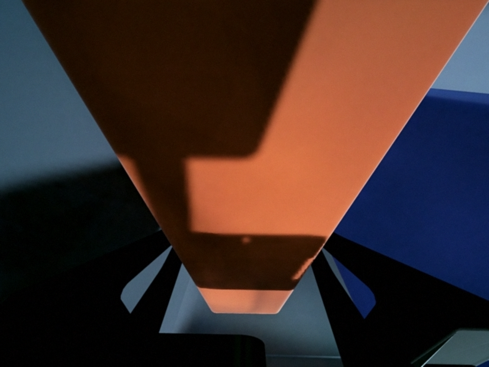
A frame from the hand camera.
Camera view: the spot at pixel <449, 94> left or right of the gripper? right
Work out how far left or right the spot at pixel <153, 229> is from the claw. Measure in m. 0.091 m to the left
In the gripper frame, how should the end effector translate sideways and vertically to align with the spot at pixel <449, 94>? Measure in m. 0.119 m to the right / 0.089 m up
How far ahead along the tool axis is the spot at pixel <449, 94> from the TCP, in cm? roughly 1.1 cm
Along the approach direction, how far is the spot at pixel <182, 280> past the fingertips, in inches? roughly 1.2 in
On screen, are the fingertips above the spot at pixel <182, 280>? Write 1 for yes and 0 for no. 1
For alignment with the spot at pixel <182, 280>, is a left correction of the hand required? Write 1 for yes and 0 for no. 1
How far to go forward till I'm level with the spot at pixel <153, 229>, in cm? roughly 1.7 cm
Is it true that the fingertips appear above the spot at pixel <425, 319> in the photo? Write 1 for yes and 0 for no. 1
